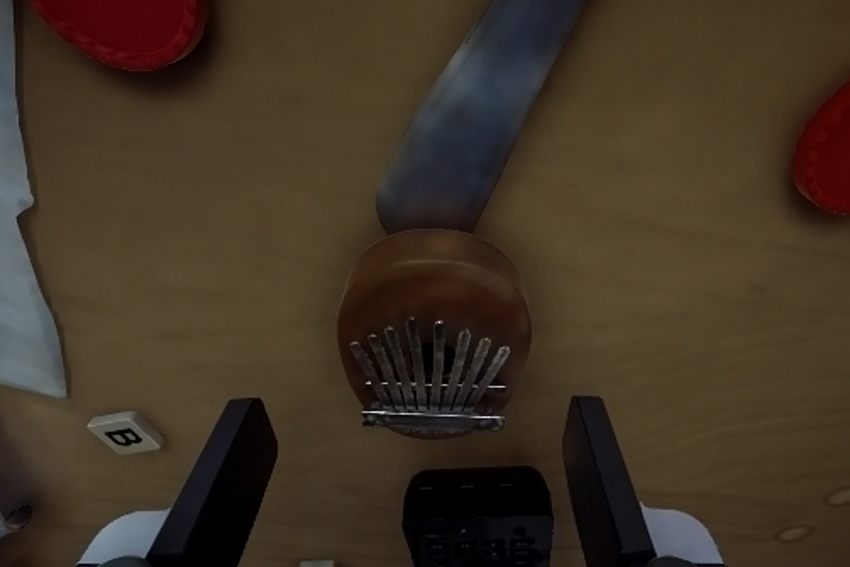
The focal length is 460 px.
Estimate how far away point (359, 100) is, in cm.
9.8
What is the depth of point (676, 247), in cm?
12.1
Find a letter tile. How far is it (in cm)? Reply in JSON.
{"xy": [143, 435], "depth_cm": 16.5}
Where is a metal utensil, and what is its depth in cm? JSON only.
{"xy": [480, 82], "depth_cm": 9.2}
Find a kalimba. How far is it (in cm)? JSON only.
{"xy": [420, 303], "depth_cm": 10.8}
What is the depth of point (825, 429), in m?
0.168
